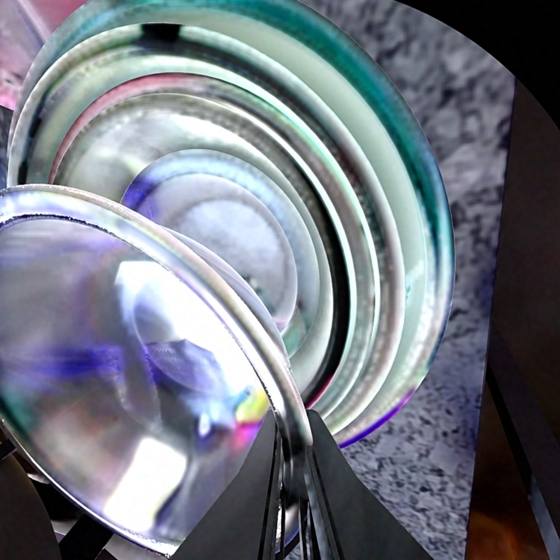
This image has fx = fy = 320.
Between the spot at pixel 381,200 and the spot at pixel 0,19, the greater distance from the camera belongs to the spot at pixel 0,19.
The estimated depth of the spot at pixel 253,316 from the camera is 7.4 cm.
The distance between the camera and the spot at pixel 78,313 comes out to 15.2 cm.
